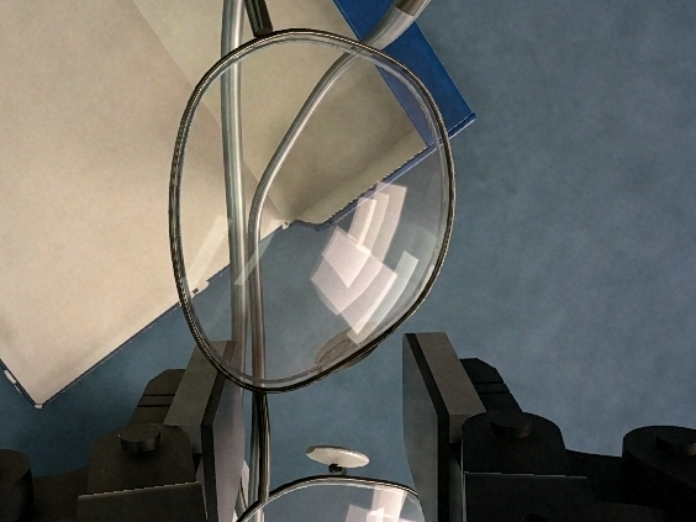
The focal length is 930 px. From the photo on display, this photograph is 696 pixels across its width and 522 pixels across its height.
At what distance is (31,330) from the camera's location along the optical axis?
9.84 inches

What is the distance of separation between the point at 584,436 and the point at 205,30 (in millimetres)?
177

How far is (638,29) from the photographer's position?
0.307 metres

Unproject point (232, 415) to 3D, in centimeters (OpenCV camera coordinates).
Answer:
(-1.8, 2.4, 14.3)

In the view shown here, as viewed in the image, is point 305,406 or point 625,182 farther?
point 625,182

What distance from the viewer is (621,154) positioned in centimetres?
30.8

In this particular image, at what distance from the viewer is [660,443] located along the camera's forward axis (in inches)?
4.29

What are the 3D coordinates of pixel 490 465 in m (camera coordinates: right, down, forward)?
(0.016, 0.023, 0.106)

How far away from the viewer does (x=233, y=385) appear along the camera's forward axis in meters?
0.146

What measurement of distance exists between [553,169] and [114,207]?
139mm

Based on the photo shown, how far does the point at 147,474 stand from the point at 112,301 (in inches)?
6.21

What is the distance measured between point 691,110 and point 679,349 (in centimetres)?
8.1

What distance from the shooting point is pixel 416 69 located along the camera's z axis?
0.244 meters

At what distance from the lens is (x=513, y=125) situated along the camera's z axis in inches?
11.61

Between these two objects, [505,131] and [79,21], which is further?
[505,131]

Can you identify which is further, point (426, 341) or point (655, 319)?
point (655, 319)

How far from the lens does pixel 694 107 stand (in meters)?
0.316
